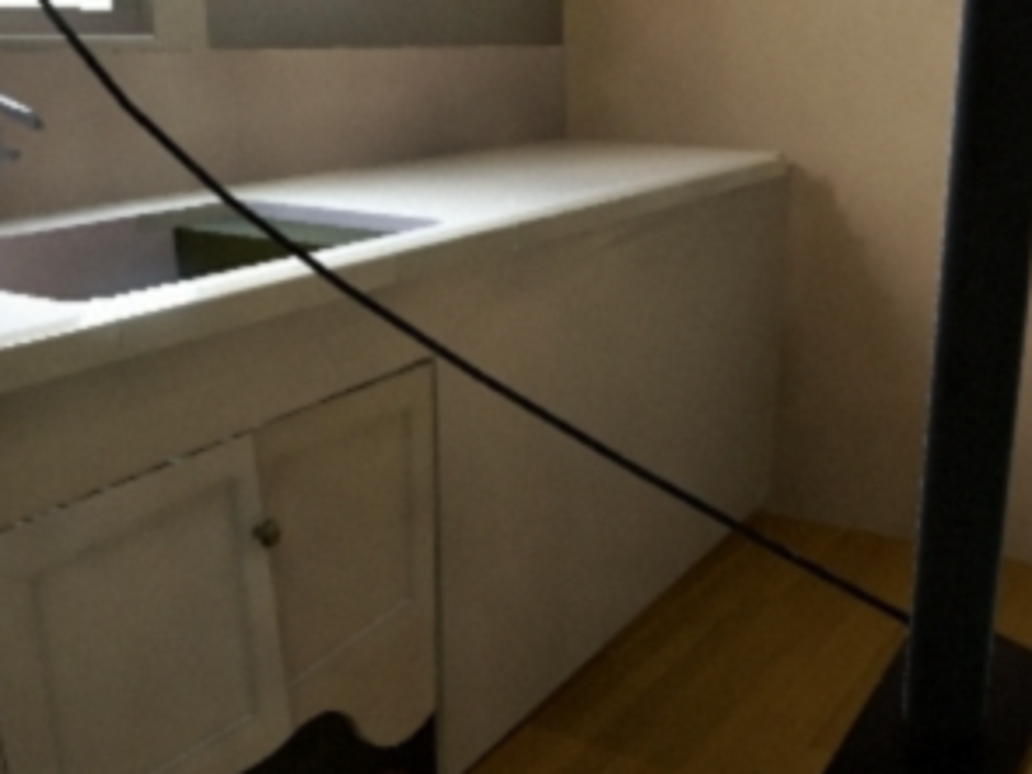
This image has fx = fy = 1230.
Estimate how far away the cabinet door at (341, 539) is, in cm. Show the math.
True span ≈ 45.7 cm
Endpoints: (341, 393), (341, 714)
Apparent span = 714 − 393 = 321 px
Depth = focal length × true span / apparent span = 1230 × 45.7 / 321 = 175.1 cm
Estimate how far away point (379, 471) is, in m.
1.714
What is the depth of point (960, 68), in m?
0.445
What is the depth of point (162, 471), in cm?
133.4
